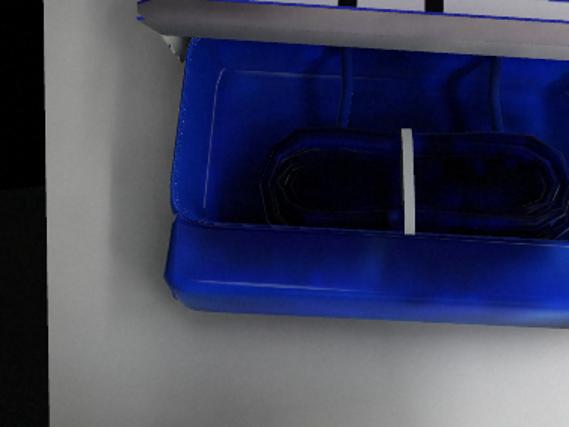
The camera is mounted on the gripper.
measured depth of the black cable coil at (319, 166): 0.15 m.
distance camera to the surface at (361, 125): 0.16 m.
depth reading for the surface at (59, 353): 0.15 m.
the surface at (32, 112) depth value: 1.06 m.
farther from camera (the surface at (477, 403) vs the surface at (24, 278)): The surface at (24, 278).
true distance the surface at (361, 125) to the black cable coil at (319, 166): 0.02 m.
